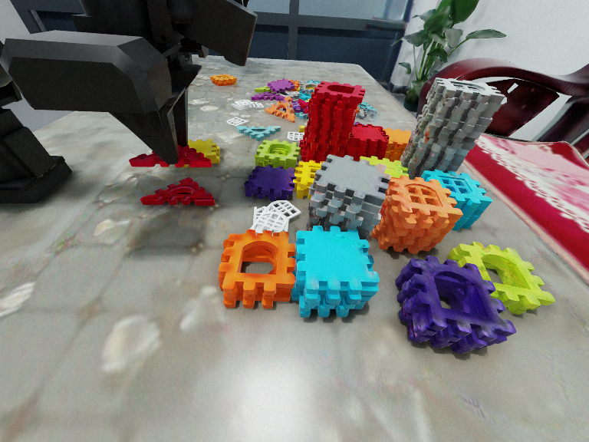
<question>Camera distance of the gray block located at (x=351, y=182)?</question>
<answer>I'd say 17 cm.</answer>
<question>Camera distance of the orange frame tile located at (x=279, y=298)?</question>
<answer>I'd say 17 cm.</answer>
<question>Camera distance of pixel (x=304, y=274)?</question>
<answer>I'd say 15 cm.</answer>
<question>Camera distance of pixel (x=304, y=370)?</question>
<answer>I'd say 14 cm.</answer>
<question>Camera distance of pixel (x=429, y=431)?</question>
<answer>I'd say 12 cm.</answer>
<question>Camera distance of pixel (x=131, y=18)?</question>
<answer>I'd say 14 cm.</answer>
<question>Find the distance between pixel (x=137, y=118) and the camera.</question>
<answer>Roughly 17 cm from the viewpoint.</answer>
